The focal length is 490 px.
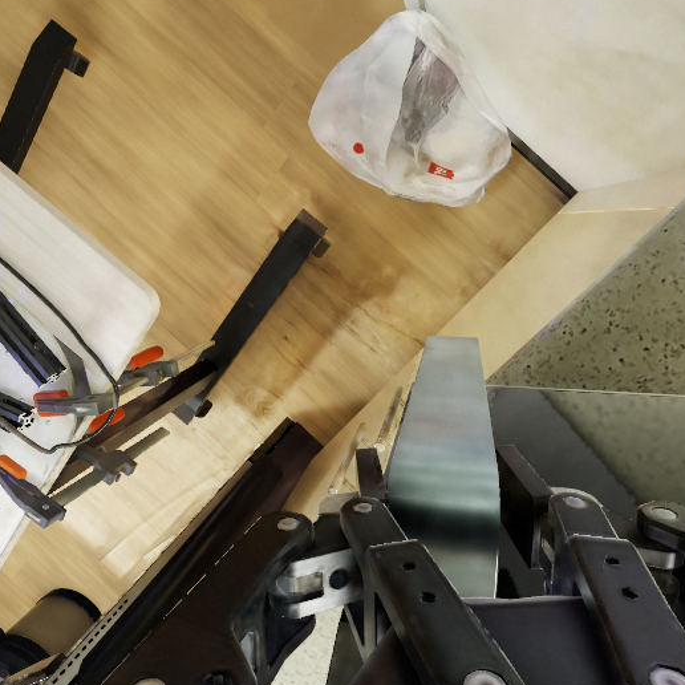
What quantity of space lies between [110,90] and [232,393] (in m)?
0.87

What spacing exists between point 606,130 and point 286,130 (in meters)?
0.80

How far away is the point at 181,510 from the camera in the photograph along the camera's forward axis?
1.56 metres

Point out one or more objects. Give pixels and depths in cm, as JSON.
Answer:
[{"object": "white plastic bag", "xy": [389, 92], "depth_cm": 89.4}]

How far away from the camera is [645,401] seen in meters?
0.29

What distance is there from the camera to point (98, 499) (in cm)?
162.5

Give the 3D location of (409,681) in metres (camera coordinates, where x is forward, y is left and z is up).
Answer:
(0.076, -0.010, -0.052)

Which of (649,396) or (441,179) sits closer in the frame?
(649,396)

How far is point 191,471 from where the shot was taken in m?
1.51

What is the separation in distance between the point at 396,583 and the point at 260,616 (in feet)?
0.10

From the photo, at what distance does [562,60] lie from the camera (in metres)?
0.53

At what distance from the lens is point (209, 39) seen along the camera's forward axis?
1.19 meters

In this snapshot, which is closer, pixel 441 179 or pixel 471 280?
pixel 441 179

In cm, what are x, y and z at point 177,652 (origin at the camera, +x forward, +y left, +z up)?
(7.9, 2.6, -5.0)

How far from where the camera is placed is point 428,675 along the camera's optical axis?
7.0 cm

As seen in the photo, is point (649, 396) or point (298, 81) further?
point (298, 81)

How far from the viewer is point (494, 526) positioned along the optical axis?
12.9 cm

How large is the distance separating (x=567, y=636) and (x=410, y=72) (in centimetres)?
95.6
